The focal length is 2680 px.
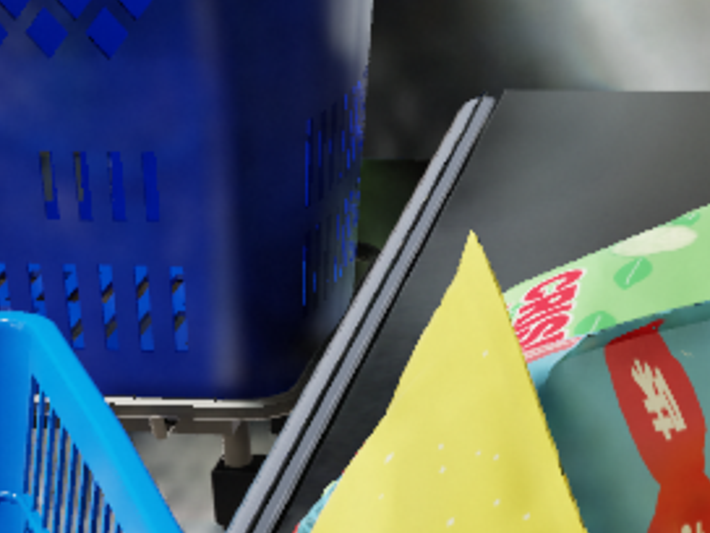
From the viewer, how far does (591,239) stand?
45.70 inches

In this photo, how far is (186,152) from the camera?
1.188 meters

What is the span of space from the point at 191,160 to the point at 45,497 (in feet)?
0.559

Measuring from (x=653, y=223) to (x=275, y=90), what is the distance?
178mm

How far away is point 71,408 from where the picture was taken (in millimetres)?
1070

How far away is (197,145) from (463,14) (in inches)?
11.76

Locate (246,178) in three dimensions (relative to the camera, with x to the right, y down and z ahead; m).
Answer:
(-0.048, -0.039, 1.198)

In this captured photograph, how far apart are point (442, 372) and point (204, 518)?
83.2 cm

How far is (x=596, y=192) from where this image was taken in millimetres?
1218

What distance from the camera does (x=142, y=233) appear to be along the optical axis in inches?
47.69

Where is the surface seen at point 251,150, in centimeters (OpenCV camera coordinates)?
(-4.6, -5.2, 119.4)

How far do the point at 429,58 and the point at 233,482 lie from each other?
0.902 feet

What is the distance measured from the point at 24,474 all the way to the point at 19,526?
0.080ft

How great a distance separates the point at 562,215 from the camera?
46.90 inches

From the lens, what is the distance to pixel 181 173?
1.193 m

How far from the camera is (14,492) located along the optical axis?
3.804 ft

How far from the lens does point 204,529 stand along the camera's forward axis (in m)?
1.380

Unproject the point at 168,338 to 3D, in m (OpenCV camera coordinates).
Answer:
(-0.086, 0.033, 1.233)
